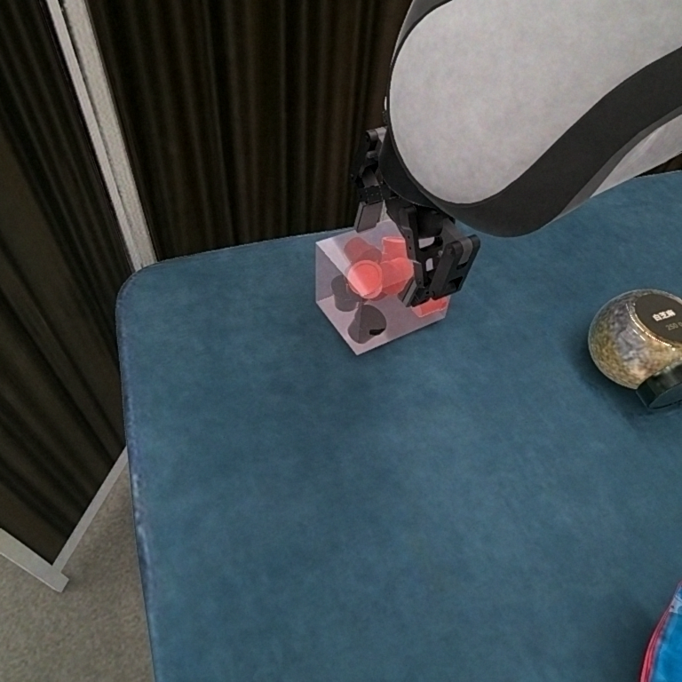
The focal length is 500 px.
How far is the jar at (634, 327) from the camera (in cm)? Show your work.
True span ≈ 9.4 cm
Edges: (634, 290), (634, 388)
Apparent span = 388 - 290 = 98 px
Distance from the camera = focal length * true span / apparent span = 500 * 9.4 / 98 = 48.0 cm
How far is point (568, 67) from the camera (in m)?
0.139
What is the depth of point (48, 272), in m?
0.721
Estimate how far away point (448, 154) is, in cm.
17.5
